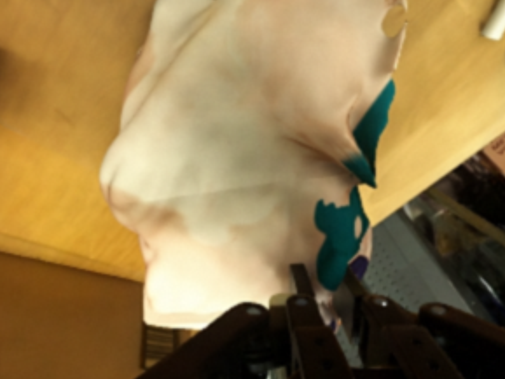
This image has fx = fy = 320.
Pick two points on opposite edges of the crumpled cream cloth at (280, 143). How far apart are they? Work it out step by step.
Physical span ≈ 12.0 cm
Edges: (120, 118), (375, 158)
Apparent span = √((375 − 120)² + (158 − 118)²) = 258 px
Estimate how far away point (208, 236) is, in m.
0.168
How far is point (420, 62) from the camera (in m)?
0.222
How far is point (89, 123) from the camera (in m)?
0.208
